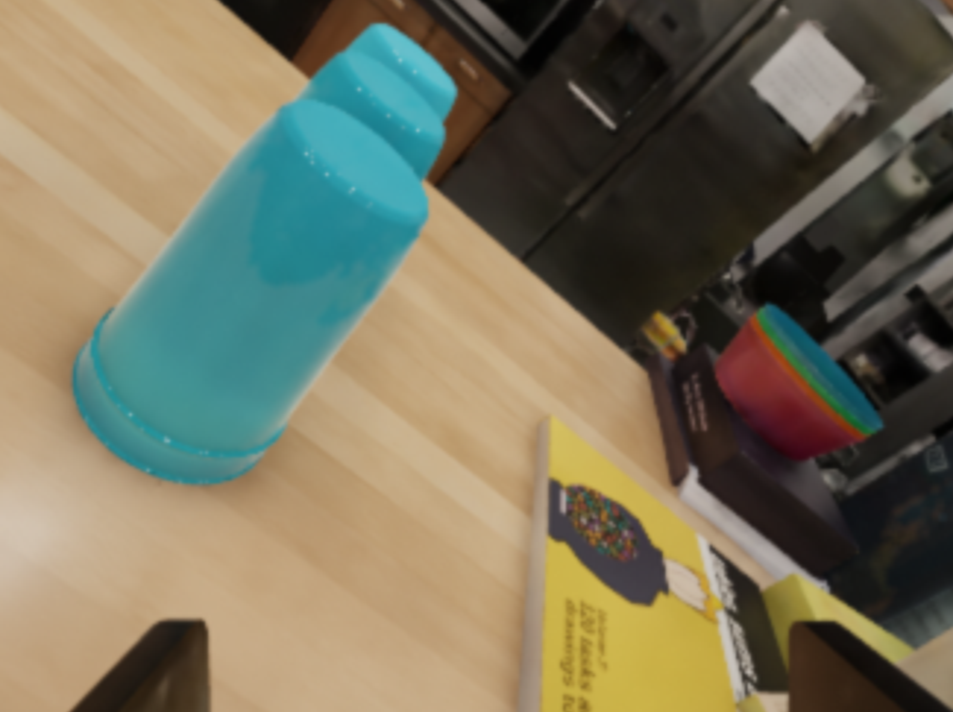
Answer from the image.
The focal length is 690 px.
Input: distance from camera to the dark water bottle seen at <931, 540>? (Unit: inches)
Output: 19.6 in
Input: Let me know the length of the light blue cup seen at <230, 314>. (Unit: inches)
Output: 5.1 in
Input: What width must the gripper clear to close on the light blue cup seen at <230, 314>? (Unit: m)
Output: 0.059 m
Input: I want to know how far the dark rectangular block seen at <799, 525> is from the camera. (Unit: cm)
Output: 49.5 cm
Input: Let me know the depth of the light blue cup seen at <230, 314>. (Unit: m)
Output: 0.194 m
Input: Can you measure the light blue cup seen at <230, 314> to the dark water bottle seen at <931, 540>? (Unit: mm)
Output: 532 mm
